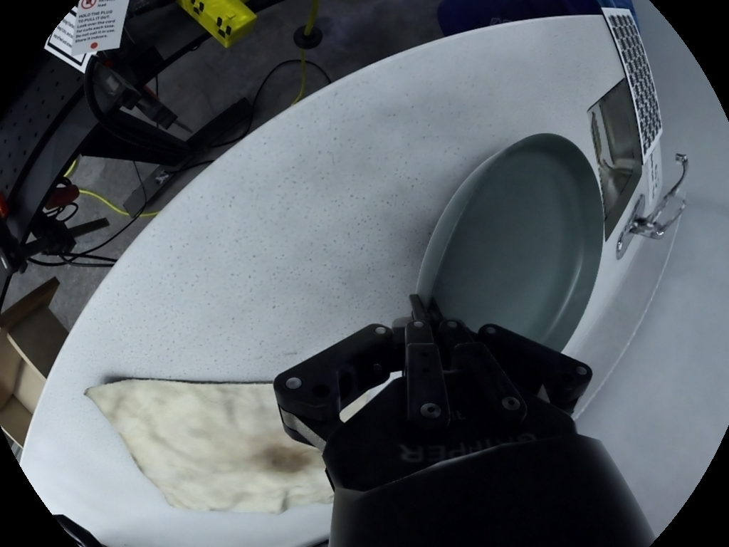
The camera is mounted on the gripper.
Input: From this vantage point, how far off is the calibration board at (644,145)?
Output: 36.6 cm.
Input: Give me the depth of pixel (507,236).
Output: About 19.2 cm from the camera.
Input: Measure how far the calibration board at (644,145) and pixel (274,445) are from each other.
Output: Just about 96.6 cm.
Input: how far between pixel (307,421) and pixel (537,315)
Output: Somewhere around 26.5 cm.
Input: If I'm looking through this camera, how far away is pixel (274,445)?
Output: It's 24.8 cm away.
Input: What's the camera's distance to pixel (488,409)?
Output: Pixel (488,409) sits about 7.0 cm away.
